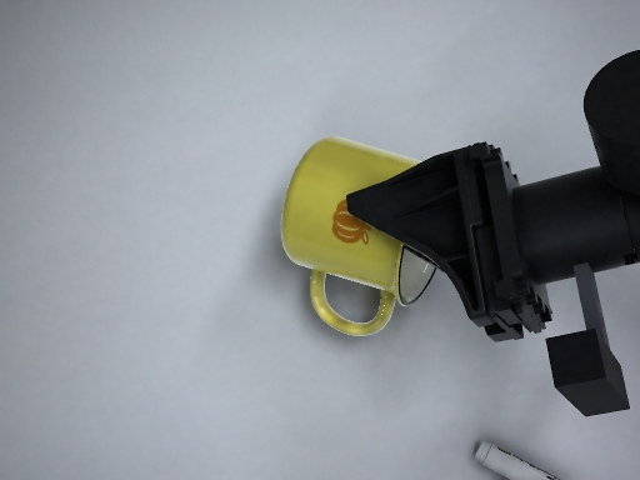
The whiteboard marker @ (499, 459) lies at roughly sixty-four centimetres from the camera.
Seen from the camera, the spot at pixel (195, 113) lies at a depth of seventy-seven centimetres.
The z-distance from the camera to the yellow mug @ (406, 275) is sixty-seven centimetres.
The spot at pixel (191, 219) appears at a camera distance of seventy-three centimetres.
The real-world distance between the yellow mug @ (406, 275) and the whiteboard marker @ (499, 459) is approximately thirteen centimetres.
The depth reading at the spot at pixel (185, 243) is seventy-three centimetres.
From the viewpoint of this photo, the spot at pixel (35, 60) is seventy-nine centimetres away.
